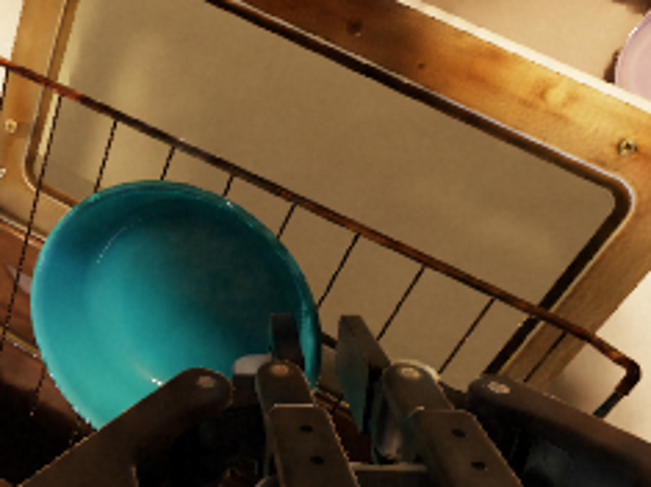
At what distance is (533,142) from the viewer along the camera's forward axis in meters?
0.27

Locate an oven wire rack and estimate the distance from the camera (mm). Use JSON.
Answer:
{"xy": [317, 208], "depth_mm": 199}

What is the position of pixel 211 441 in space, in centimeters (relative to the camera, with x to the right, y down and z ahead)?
(-2.7, 4.6, 11.1)

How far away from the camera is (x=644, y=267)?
27.6 centimetres

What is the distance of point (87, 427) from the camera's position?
0.33 meters

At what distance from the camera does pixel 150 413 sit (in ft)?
0.32

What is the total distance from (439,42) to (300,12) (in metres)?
0.07

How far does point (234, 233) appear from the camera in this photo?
0.20m

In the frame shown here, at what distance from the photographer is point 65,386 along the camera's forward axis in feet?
0.62

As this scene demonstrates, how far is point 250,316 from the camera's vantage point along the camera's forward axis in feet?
0.69

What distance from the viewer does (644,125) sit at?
263 millimetres

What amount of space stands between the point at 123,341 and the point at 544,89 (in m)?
0.22

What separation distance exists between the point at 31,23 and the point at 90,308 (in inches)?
6.89

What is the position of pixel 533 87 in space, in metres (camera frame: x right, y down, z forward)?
(0.085, -0.067, 0.262)
